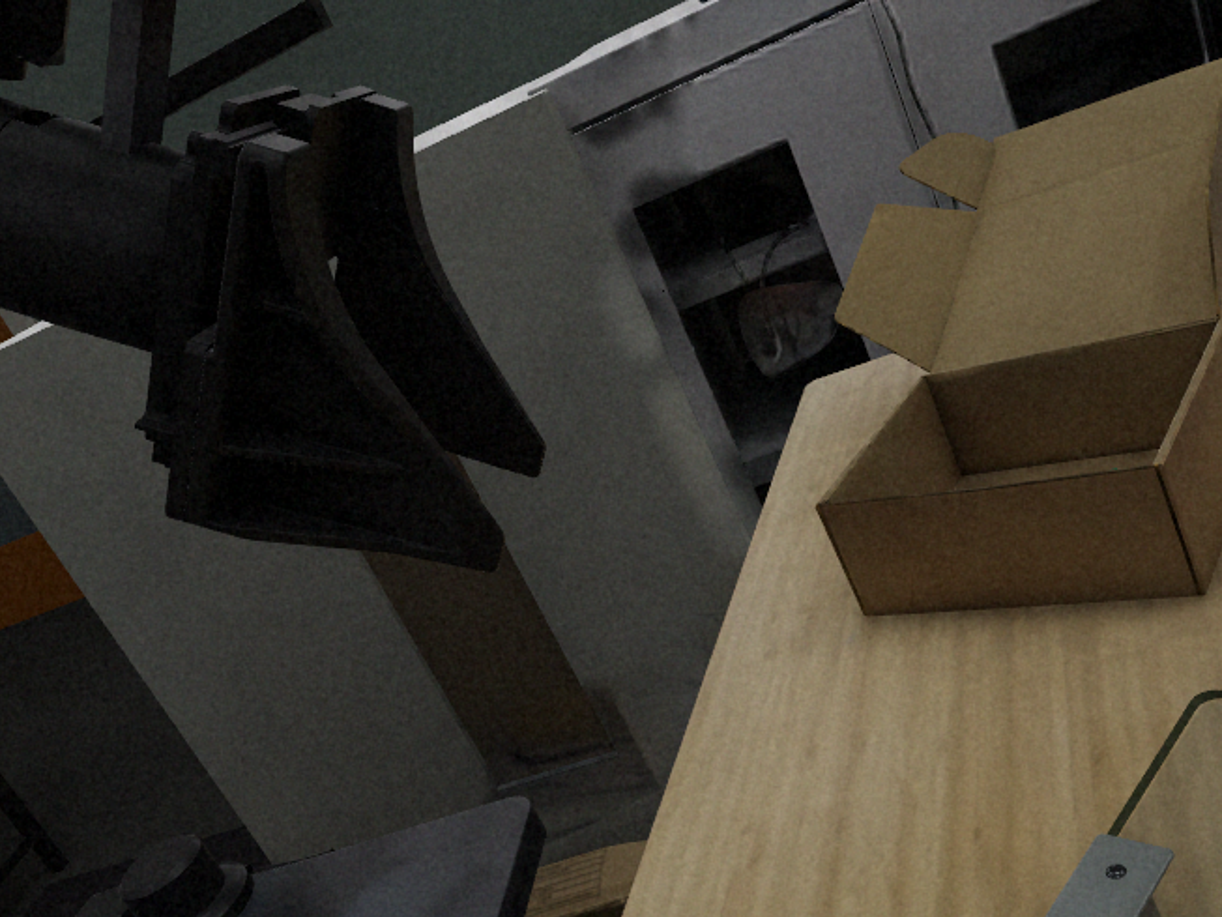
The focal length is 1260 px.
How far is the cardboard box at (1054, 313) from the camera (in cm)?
70.4
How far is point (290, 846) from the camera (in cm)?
189.6
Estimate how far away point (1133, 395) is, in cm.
67.5
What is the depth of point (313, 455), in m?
0.325
